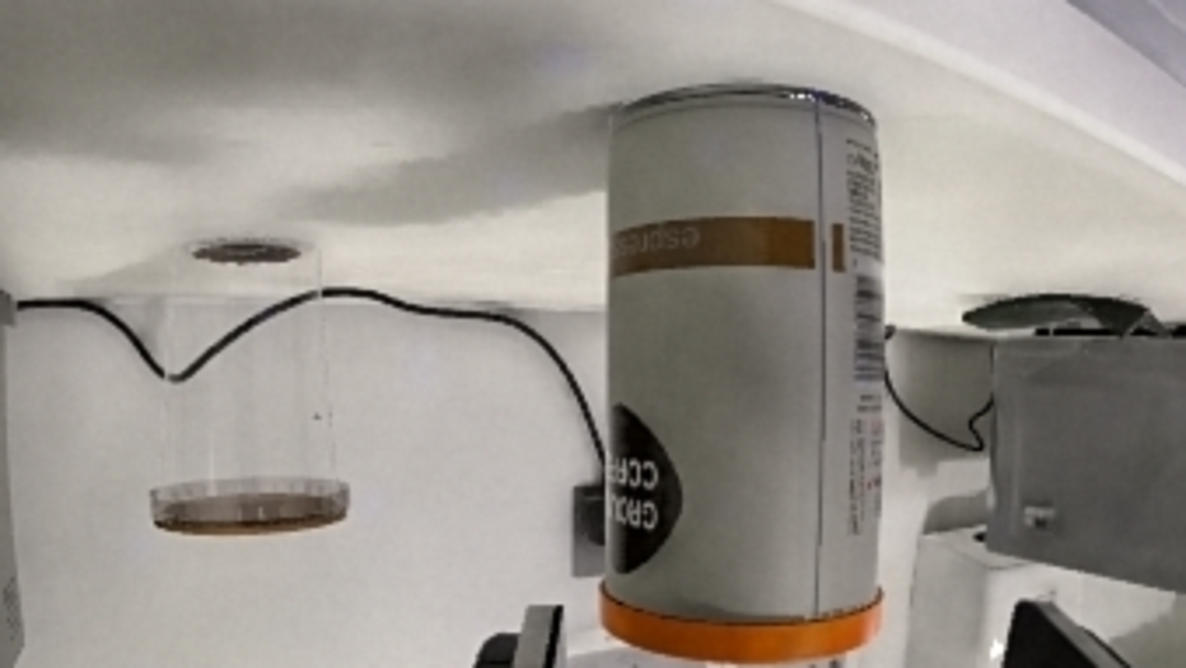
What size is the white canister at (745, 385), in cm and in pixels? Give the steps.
Physical size ≈ 12.2 cm
Opposite edges: (745, 84), (745, 622)
Size in pixels = 622 − 84 = 538 px
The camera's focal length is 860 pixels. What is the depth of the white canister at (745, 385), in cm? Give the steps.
Distance from the camera = focal length × physical size / size in pixels = 860 × 12.2 / 538 = 19.5 cm
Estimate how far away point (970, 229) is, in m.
0.338
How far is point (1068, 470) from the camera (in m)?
0.770
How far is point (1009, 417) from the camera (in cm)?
83.6
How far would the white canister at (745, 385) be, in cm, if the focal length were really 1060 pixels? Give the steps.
Distance from the camera = focal length × physical size / size in pixels = 1060 × 12.2 / 538 = 24.0 cm
